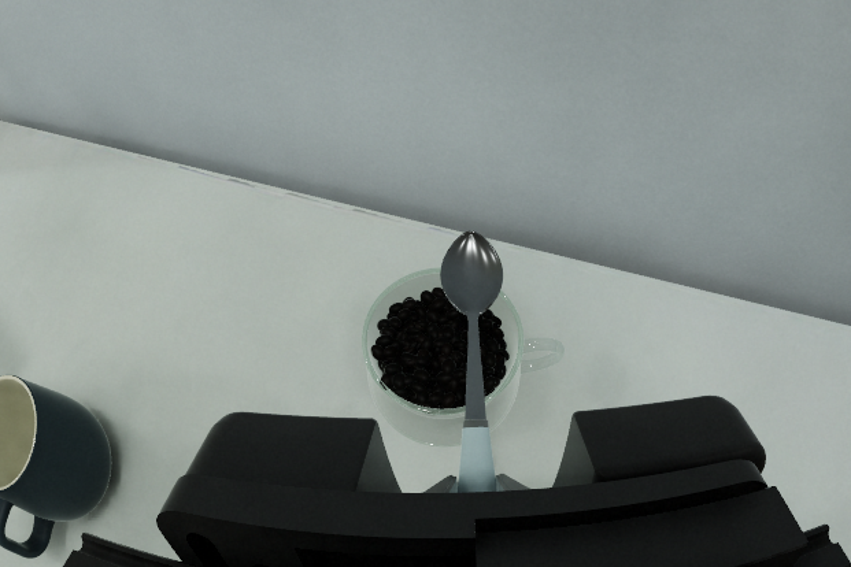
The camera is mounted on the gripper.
How far left or right, up or down, and forward or back must the fingertips move to reach the cup @ [4, 445]?
Answer:
That's 34.0 cm to the left, 9.4 cm down and 4.3 cm forward.
What depth would a depth sensor at the camera report for the clear coffee cup @ [410, 425]?
Answer:
Somewhere near 26.1 cm.
Left or right of the claw is the clear coffee cup @ [410, 425]?
Answer:
Left, that's it.
